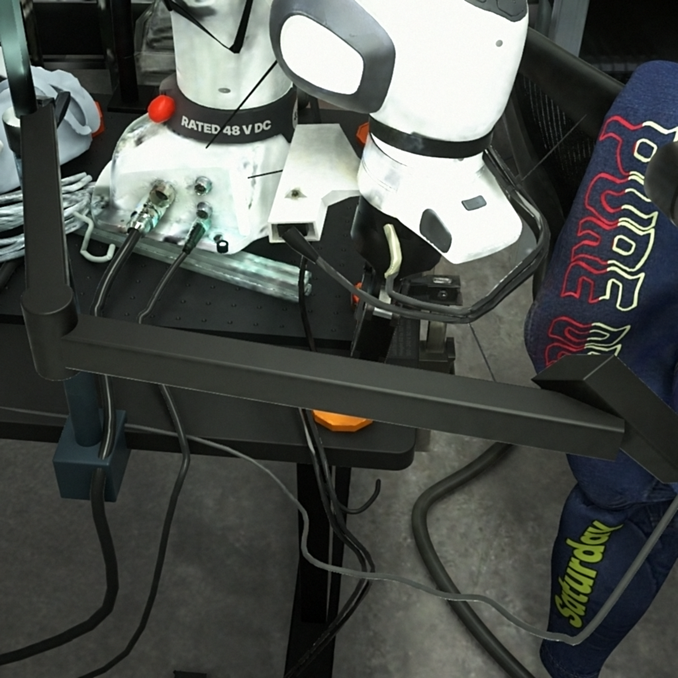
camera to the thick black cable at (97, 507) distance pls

36.2 inches

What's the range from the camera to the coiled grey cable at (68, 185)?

46.3 inches

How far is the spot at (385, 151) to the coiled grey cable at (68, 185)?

21.2 inches

